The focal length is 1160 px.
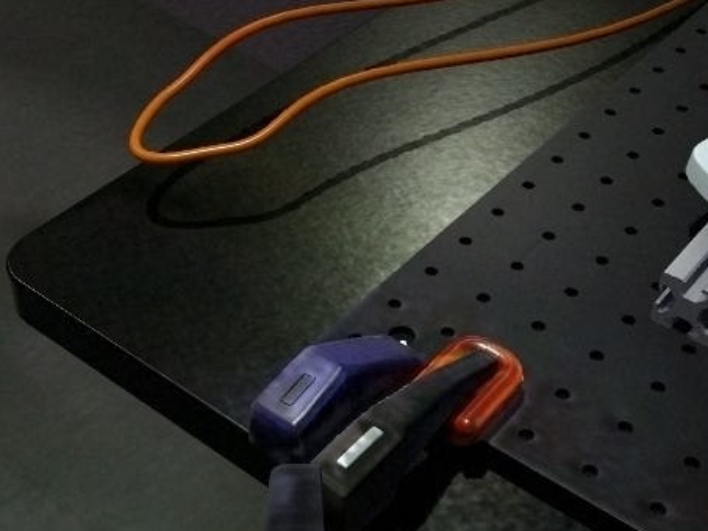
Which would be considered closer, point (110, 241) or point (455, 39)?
point (110, 241)

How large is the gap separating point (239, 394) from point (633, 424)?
5.72 inches

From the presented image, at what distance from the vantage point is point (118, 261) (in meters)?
0.50

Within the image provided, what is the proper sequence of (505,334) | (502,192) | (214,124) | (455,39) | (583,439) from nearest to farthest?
(583,439)
(505,334)
(502,192)
(214,124)
(455,39)

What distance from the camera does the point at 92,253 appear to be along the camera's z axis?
0.50m

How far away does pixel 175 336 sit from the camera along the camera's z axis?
46.3 cm

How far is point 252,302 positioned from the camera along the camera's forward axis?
1.572 ft

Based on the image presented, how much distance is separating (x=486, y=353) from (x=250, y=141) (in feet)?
0.47

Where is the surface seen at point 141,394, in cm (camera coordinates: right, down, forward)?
(-8.6, 5.2, 46.4)

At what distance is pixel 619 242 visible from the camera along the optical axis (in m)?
0.49

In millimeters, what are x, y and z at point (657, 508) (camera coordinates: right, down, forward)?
(102, 82, 394)

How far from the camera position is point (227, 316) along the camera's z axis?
18.60 inches

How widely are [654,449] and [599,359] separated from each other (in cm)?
4.8

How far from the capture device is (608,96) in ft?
1.91

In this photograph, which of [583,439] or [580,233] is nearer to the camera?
[583,439]

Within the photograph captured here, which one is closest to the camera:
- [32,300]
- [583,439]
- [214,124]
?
[583,439]

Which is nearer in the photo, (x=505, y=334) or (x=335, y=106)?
(x=505, y=334)

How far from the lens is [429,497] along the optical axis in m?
0.41

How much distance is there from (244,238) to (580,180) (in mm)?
154

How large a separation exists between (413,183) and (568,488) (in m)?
0.19

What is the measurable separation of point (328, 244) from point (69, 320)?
11.7 cm

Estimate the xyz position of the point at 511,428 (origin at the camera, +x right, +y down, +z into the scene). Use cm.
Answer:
(5.6, 5.8, 41.5)

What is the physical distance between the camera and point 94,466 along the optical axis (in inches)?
66.03
